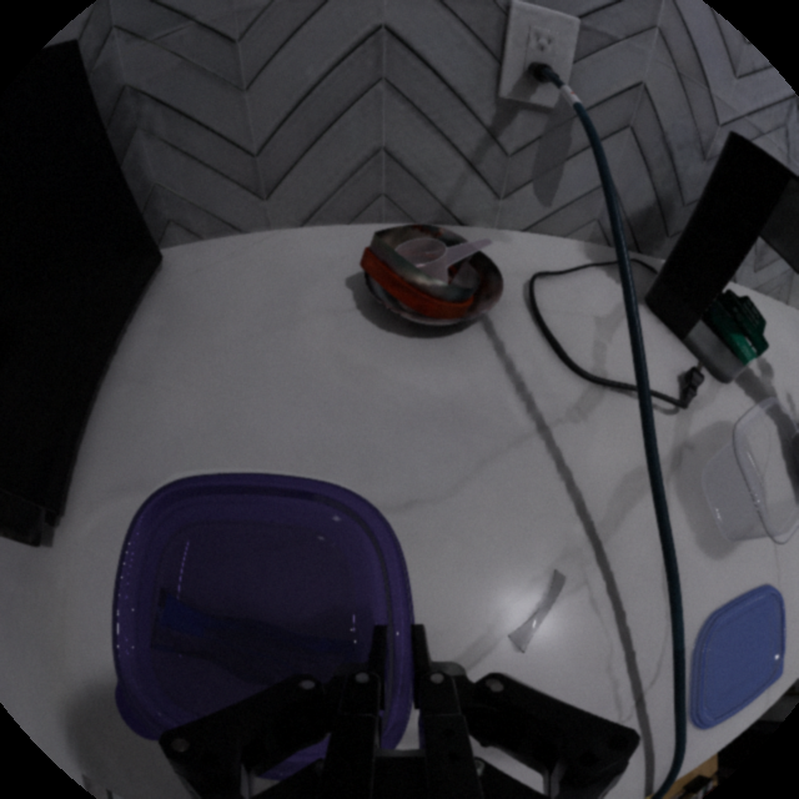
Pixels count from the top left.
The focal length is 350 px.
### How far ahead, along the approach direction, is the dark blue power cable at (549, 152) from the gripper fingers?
9.7 centimetres forward.

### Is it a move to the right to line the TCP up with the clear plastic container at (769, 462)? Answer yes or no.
yes

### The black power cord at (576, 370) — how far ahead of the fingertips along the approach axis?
13.8 centimetres forward.

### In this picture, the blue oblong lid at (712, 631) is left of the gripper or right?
Right for the blue oblong lid at (712, 631).

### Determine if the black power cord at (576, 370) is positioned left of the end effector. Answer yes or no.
no

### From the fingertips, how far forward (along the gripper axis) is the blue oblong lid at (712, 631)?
2.1 centimetres.

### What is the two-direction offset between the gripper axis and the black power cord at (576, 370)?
Move the gripper 15.9 centimetres right and 15.0 centimetres up.

